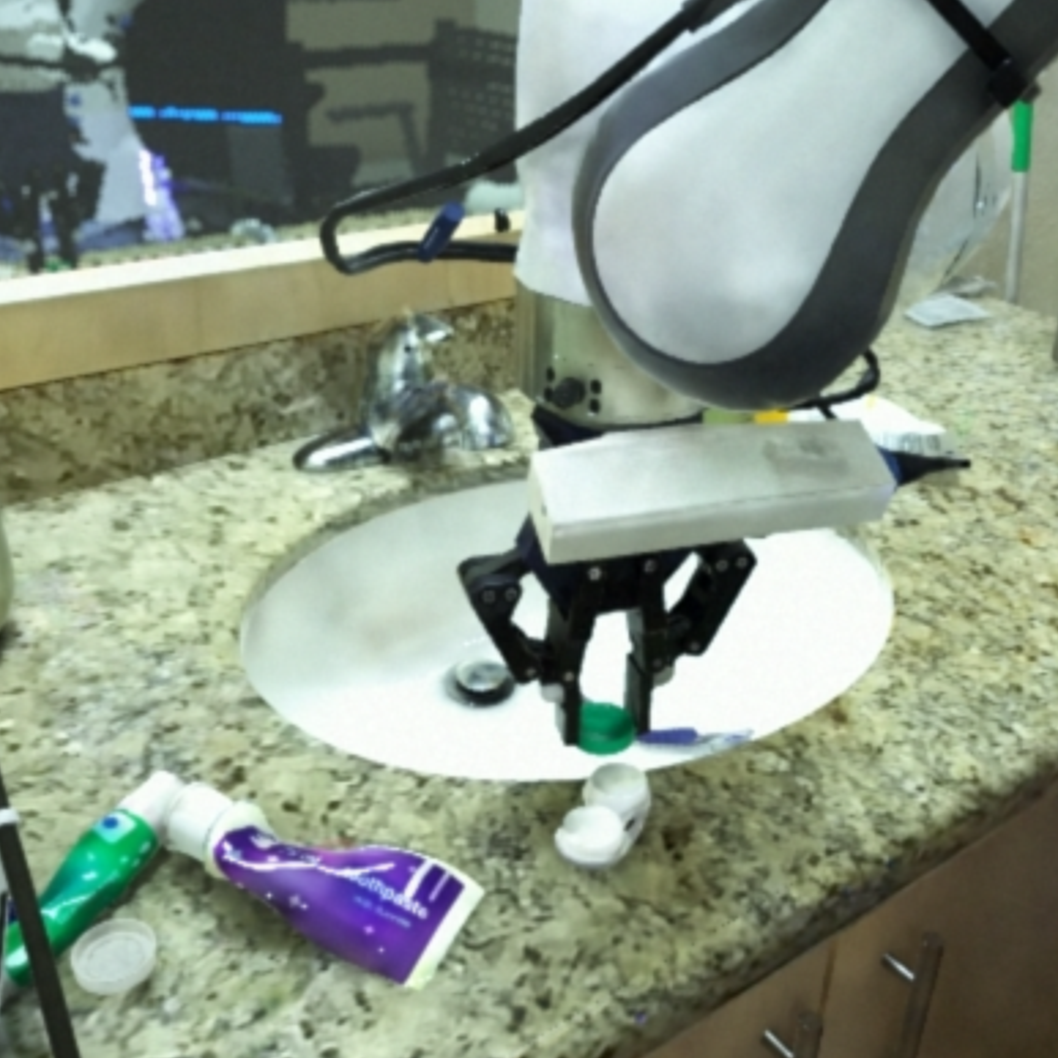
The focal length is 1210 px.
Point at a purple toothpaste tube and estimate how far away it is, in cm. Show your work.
Location: (332, 906)
Edges: (208, 833), (453, 936)
Apparent span = √((453 − 208)² + (936 − 833)²) = 266 px
Physical span ≈ 10.8 cm
Depth = focal length × physical span / apparent span = 1210 × 10.8 / 266 = 49.1 cm
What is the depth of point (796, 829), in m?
0.561
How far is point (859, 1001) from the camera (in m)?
0.671
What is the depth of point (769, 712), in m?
0.821
